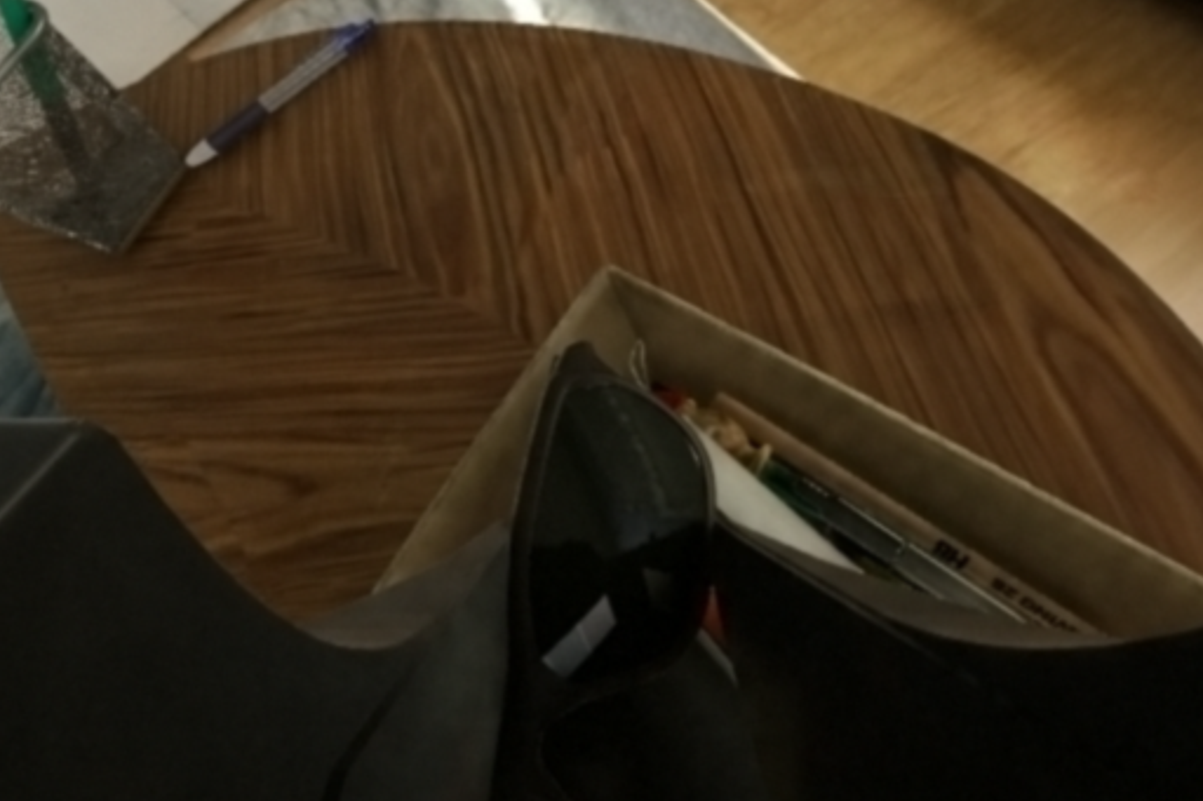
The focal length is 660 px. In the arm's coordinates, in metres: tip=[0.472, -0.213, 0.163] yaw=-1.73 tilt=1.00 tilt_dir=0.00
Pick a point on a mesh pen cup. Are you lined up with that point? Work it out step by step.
Mesh pen cup: pixel (135, 205)
Spot straight below the gripper: (666, 560)
Error right in the image ≈ -0.293 m
Error up in the image ≈ 0.193 m
Image right, in the arm's axes = (cos(yaw), sin(yaw)) = (cos(-1.73), sin(-1.73)) = (-0.159, -0.987)
Image up, in the arm's axes = (-sin(yaw), cos(yaw)) = (0.987, -0.159)
Move = error right × image right + error up × image up = -0.293 × (-0.159, -0.987) + 0.193 × (0.987, -0.159) = (0.237, 0.259) m
Goal = tip + move = (0.472, -0.213) + (0.237, 0.259) = (0.709, 0.046) m
Length of the move = √(0.237² + 0.259²) = 0.351 m
Lined up (within 0.02 m)? 0.351 ≥ 0.02, so no
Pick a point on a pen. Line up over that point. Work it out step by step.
Pen: pixel (311, 62)
Spot straight below the gripper: (666, 560)
Error right in the image ≈ -0.198 m
Error up in the image ≈ 0.282 m
Image right, in the arm's axes = (cos(yaw), sin(yaw)) = (cos(-1.73), sin(-1.73)) = (-0.159, -0.987)
Image up, in the arm's axes = (-sin(yaw), cos(yaw)) = (0.987, -0.159)
Move = error right × image right + error up × image up = -0.198 × (-0.159, -0.987) + 0.282 × (0.987, -0.159) = (0.310, 0.151) m
Goal = tip + move = (0.472, -0.213) + (0.310, 0.151) = (0.782, -0.062) m
Length of the move = √(0.310² + 0.151²) = 0.345 m
Already lined up (within 0.02 m)? 0.345 ≥ 0.02, so no
